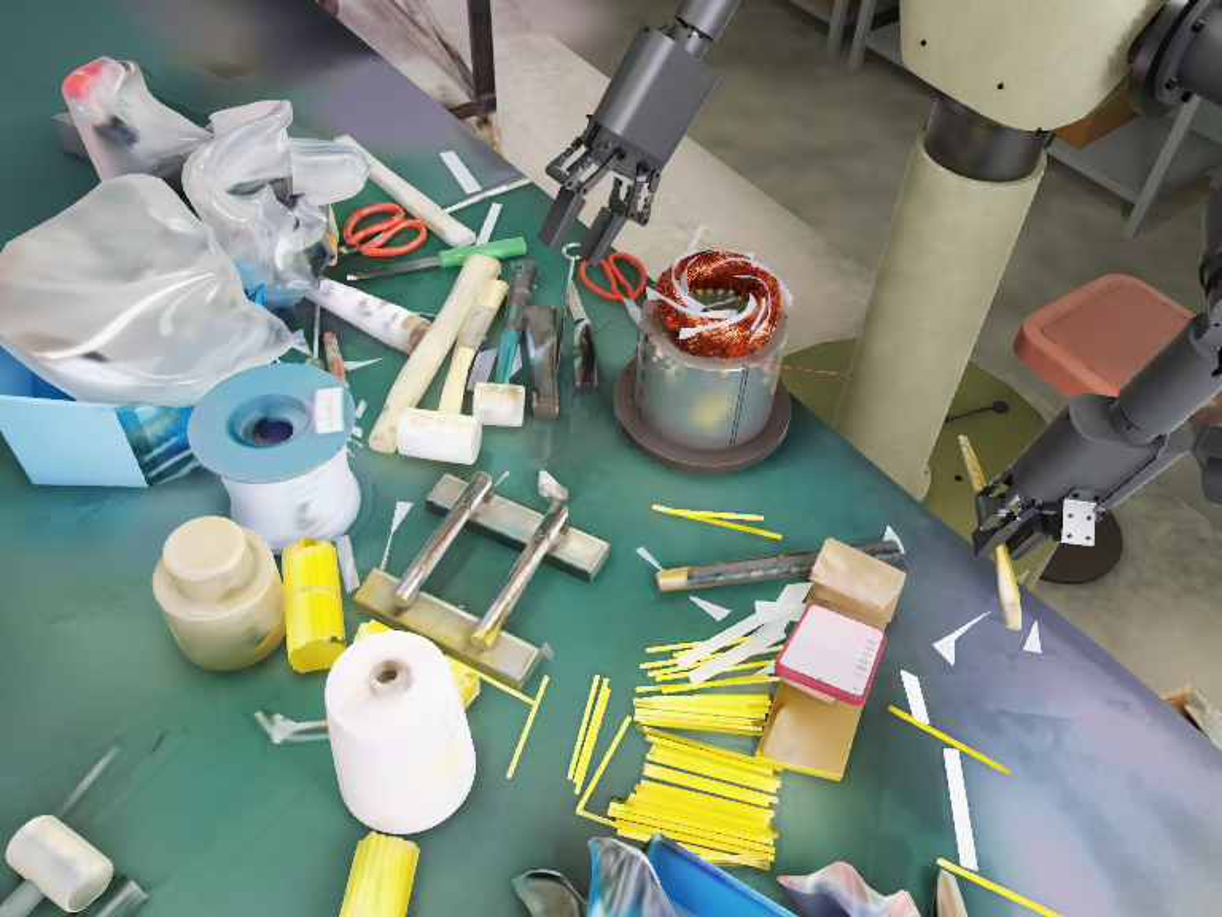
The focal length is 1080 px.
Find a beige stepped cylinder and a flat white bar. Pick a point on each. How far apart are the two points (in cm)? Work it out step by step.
Beige stepped cylinder: pixel (229, 588), depth ≈ 96.7 cm
Flat white bar: pixel (406, 195), depth ≈ 149.7 cm
Offset across the image ≈ 48.6 cm
Depth offset = 149.7 - 96.7 = 53.0 cm
Straight-line distance = √(offset across the image² + depth offset²) = √(48.6² + 53.0²) = 71.9 cm
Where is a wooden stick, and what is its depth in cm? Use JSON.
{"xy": [1009, 599], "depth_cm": 93.7}
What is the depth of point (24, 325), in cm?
104.5
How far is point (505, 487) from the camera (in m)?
1.187
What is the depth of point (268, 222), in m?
1.227
